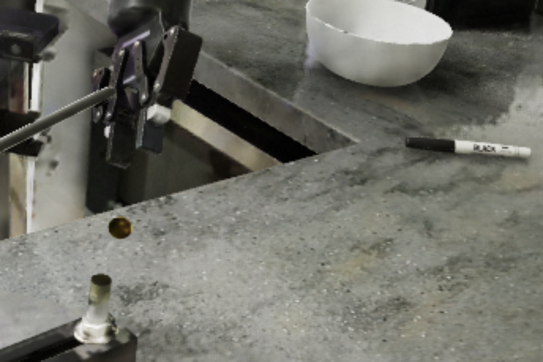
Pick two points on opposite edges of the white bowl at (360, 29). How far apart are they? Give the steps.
Physical span ≈ 15.3 cm
Edges: (307, 30), (443, 52)
Apparent span = sqrt((443 - 307)^2 + (52 - 30)^2) = 138 px
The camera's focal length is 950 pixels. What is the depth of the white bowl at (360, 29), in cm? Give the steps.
Depth = focal length * physical span / apparent span = 950 * 15.3 / 138 = 105.3 cm
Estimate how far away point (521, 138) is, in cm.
100.5
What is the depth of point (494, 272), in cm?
73.9
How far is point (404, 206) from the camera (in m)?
0.81
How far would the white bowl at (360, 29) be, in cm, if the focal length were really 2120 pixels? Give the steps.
Depth = focal length * physical span / apparent span = 2120 * 15.3 / 138 = 235.0 cm
